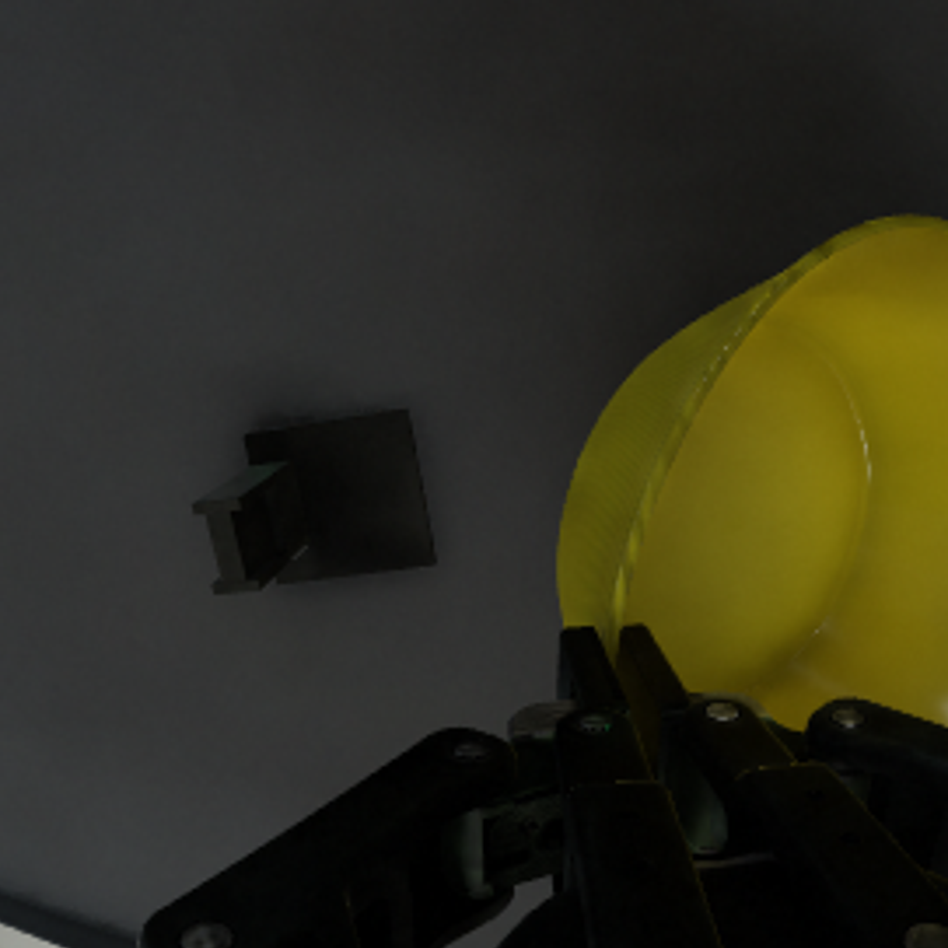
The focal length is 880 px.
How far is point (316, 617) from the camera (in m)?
0.336
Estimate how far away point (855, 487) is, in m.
0.264
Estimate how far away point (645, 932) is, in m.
0.073
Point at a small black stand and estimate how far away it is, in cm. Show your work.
Pixel: (299, 480)
Endpoints: (297, 423), (321, 580)
Size in the image = √((321 − 297)² + (580 − 423)²) = 159 px
Actual size ≈ 5.9 cm
Distance from the camera = focal length × actual size ÷ size in the image = 880 × 5.9 ÷ 159 = 32.7 cm
